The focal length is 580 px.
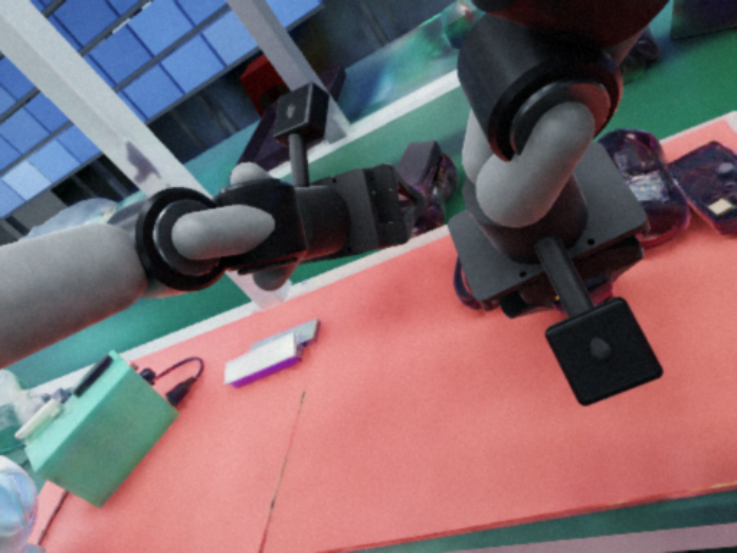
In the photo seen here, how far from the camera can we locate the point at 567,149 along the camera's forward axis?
229 millimetres

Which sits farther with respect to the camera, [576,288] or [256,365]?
[256,365]

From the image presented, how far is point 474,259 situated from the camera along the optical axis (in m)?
0.35

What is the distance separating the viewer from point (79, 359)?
96.6 cm

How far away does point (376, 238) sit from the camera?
45.4 centimetres

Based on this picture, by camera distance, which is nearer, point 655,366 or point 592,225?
point 655,366

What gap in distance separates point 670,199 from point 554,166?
0.20 meters

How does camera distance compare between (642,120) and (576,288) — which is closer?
(576,288)

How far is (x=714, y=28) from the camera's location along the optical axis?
58.8 centimetres

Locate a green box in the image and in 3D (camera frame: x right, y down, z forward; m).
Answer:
(110, 424), at (-0.258, 0.147, 0.578)

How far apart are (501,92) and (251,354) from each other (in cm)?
43.8

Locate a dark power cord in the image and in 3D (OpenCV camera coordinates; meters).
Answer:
(176,392), at (-0.208, 0.126, 0.627)

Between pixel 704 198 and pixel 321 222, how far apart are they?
0.27 meters

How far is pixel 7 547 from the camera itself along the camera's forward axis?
44.2 cm

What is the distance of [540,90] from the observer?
0.737ft

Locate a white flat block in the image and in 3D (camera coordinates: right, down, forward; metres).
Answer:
[256,367], at (-0.111, 0.091, 0.576)

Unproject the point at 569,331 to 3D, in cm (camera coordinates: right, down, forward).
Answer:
(9.8, 2.7, 28.3)

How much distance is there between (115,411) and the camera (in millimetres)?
580

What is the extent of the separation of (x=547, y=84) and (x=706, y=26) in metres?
0.49

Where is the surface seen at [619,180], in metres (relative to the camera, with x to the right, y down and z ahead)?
(0.139, -0.053, 0.321)
